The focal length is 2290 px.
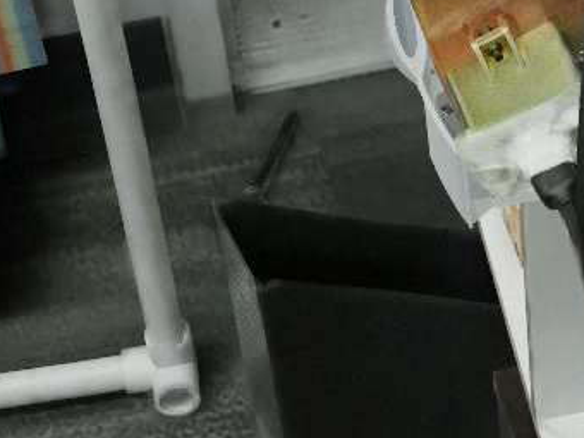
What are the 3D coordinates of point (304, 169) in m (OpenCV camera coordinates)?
(0.013, -0.050, 2.281)

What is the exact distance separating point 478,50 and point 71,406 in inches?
58.69

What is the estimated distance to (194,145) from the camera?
232.0 cm

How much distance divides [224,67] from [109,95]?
486 millimetres

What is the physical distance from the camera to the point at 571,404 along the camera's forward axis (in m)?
1.366

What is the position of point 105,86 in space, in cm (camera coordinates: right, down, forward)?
(-14.6, -10.4, 180.2)

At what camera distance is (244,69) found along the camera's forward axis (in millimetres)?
2386

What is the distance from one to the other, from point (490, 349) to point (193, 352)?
319mm

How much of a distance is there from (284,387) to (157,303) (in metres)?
0.213

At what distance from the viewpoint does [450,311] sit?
183.9cm

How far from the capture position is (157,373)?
2.080 m

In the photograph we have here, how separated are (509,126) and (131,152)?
4.033ft

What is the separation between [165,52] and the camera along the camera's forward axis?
7.381 feet

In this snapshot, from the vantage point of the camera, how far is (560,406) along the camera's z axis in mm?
1366

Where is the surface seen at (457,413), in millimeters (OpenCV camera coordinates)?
(141, 165, 1942)

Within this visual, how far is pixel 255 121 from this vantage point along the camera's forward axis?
7.656ft

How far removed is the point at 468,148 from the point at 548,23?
0.046 m

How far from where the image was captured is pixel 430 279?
195.7cm
